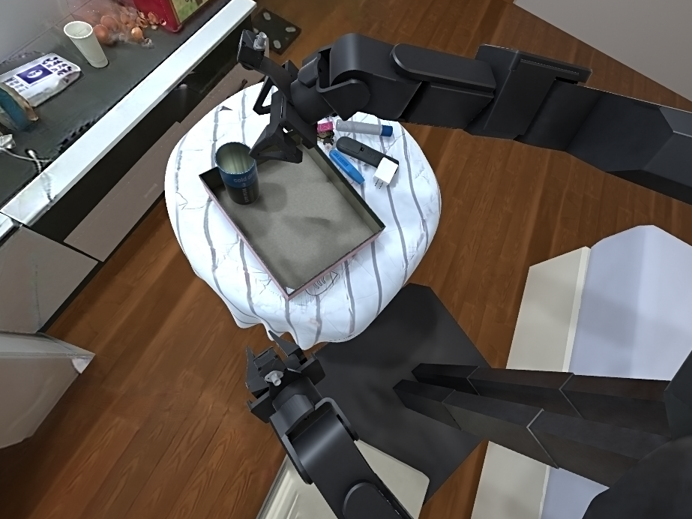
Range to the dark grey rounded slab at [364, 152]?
About 0.682 m
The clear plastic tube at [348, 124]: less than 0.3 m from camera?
No
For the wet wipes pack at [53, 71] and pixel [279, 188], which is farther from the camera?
The wet wipes pack at [53, 71]
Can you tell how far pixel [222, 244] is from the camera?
About 0.567 m
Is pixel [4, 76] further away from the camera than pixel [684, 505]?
Yes
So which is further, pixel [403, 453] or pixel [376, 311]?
Pixel [403, 453]
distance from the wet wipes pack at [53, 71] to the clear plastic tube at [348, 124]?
About 0.995 m
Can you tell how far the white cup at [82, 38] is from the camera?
About 0.900 m
